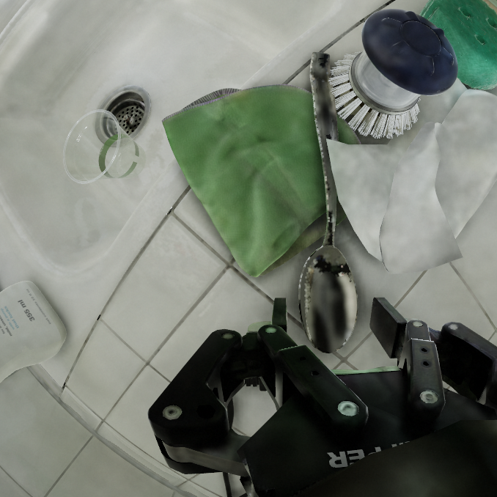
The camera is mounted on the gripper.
how do i move the hand so it points straight at the clear cup at 95,157, left/right and up/down
Answer in a sentence. Answer: Move 30cm to the left and 14cm up to align with the clear cup at 95,157.
Calculate the gripper-frame translation, excluding approach, that aligns the gripper with the green cloth at 268,204. Answer in a sentence. Answer: Shift it 4cm to the left and 6cm up.
Does point 496,285 appear on the right-hand side relative to the gripper? True or false? Answer: True
How much does the wrist need to advance for the fingertips to be even with the clear cup at 95,157? Tell me briefly. Answer: Still 18cm.
I need to point straight at point 314,114. How much left/right, how much up/down? Tell me briefly. Answer: Approximately 1cm to the left and 12cm up.
Would a 4.6cm advance of the TCP along its approach vector fall short of the green cloth at 268,204? True or false? Answer: False
Depth to the metal spoon at 330,297, please. Answer in a sentence. Answer: It's roughly 18cm from the lens.
